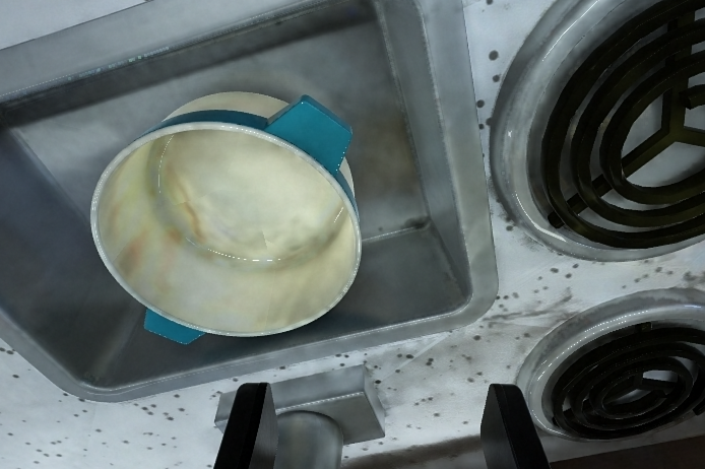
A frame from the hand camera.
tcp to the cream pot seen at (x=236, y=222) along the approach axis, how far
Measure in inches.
6.0 in
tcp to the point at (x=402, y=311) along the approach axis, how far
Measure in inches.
4.0 in
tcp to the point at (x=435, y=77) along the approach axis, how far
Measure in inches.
3.4 in
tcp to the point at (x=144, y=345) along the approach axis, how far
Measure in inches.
4.4 in
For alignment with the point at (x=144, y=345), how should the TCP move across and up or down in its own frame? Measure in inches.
left by 5.6 in, down by 4.2 in
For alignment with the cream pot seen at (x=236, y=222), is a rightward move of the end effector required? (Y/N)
N
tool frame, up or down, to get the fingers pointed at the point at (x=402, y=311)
down
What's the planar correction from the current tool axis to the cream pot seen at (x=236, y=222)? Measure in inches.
left by 3.4 in, down by 1.7 in
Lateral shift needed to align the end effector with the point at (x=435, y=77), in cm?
right by 2.1 cm
